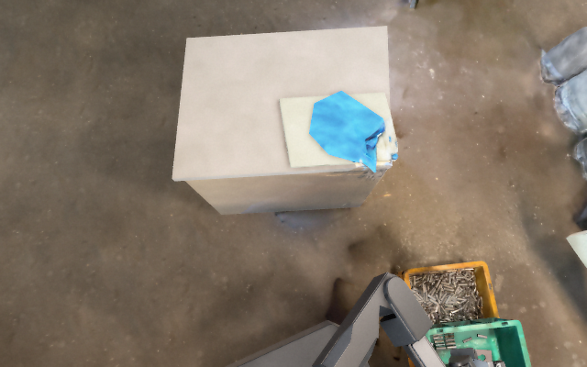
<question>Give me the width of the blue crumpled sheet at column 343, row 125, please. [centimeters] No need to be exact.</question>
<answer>19 cm</answer>
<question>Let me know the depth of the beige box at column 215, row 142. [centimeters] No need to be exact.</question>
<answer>Close to 117 cm.</answer>
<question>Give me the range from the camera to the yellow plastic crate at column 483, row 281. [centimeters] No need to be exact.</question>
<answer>151 cm or so.</answer>
